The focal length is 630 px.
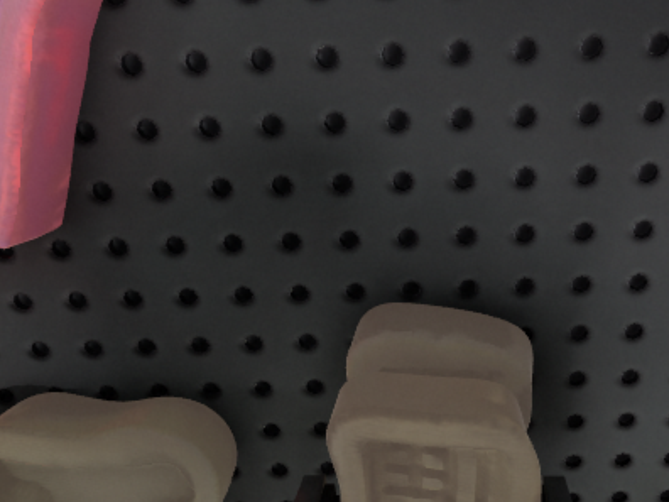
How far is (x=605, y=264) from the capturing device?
0.131 m

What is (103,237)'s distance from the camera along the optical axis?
0.498ft

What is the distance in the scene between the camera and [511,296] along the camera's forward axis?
0.139 metres

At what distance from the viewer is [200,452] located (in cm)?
15.5

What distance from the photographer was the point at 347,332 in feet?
0.494

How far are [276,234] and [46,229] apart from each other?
4.7cm

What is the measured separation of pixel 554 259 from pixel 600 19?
51mm

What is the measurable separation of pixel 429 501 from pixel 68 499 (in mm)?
101

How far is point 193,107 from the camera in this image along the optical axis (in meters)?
0.135

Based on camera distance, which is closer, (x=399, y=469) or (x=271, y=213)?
(x=399, y=469)

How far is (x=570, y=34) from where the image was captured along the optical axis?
114 millimetres

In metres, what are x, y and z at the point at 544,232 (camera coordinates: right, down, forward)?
(0.046, -0.004, 0.131)

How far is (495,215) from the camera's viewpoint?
13.2cm

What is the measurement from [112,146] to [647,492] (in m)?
0.155

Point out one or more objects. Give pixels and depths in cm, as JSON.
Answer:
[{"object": "plain beige bean-shaped mould", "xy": [110, 453], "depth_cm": 16.0}]

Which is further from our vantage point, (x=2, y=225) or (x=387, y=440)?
(x=2, y=225)

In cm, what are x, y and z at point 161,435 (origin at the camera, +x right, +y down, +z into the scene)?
(-3.8, 4.2, 15.5)
